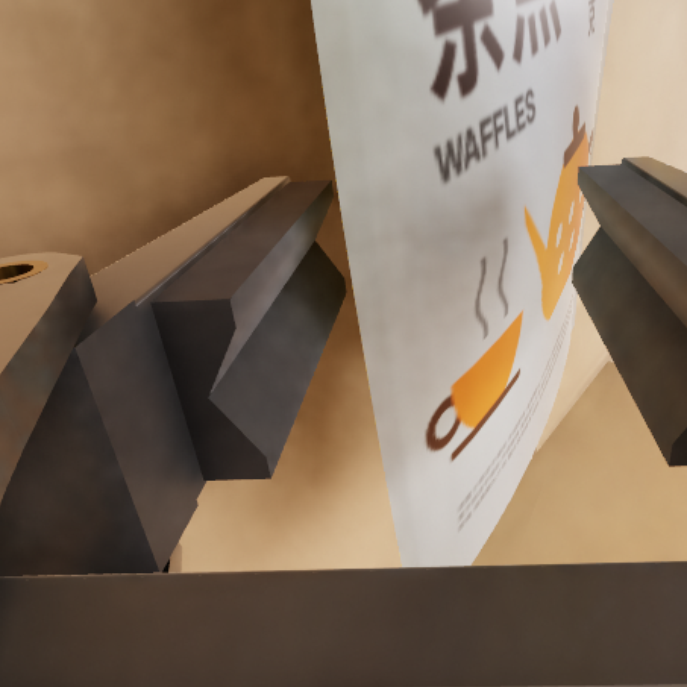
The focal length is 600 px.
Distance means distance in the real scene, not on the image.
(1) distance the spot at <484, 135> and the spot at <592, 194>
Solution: 23 millimetres
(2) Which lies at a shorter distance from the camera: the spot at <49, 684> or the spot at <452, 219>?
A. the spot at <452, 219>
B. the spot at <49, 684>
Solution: B
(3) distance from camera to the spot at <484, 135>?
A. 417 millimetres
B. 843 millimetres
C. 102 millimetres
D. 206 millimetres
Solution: C
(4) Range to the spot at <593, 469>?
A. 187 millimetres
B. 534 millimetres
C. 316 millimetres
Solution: C
